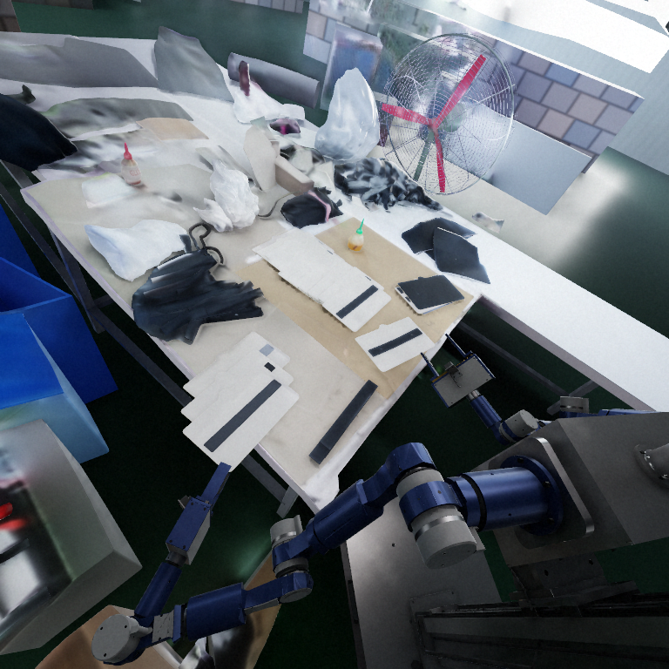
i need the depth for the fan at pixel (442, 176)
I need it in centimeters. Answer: 200 centimeters
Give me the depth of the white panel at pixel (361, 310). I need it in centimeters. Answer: 127 centimeters
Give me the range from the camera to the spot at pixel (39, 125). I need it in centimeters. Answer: 144 centimeters
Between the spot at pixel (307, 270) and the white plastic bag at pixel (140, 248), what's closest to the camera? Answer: the white plastic bag at pixel (140, 248)
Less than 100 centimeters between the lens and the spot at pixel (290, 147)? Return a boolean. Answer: false
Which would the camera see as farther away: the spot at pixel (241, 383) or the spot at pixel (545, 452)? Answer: the spot at pixel (241, 383)
